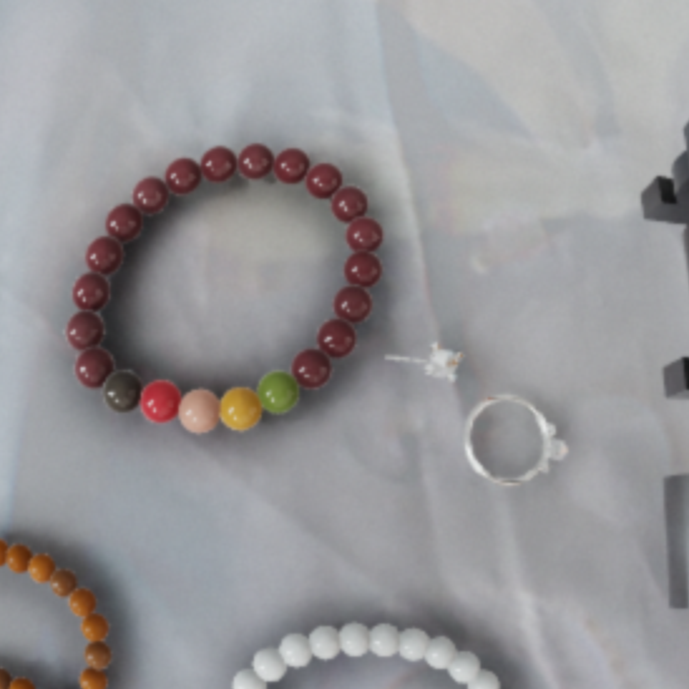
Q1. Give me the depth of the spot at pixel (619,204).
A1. 164 mm

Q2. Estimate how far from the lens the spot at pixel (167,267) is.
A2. 143 mm

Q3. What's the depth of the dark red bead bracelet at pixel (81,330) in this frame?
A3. 129 mm

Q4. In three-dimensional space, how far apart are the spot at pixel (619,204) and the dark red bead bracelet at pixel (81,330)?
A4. 132 mm

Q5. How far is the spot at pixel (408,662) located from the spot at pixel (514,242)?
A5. 98 mm

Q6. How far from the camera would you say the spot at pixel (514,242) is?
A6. 156 mm

